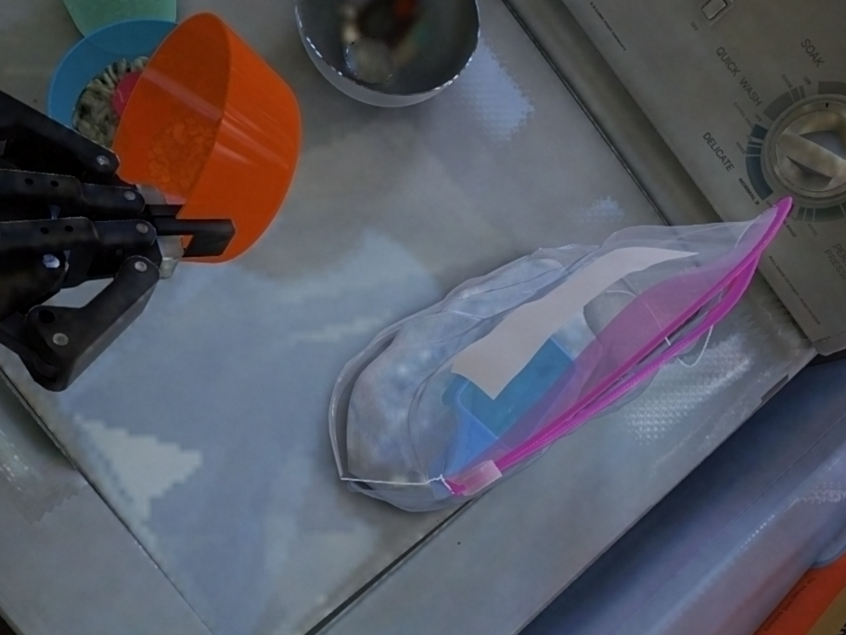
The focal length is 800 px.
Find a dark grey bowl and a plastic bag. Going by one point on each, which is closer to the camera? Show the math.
Dark grey bowl: pixel (410, 6), depth ~ 56.0 cm
Plastic bag: pixel (494, 385), depth ~ 36.3 cm
Compare the depths: 36.3 < 56.0
Closer: plastic bag
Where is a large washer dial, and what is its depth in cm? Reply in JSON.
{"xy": [813, 165], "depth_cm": 52.8}
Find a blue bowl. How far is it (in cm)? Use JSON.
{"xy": [138, 43], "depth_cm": 49.2}
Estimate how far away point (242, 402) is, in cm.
50.8
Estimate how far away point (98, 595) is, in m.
0.477
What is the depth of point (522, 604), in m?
0.545
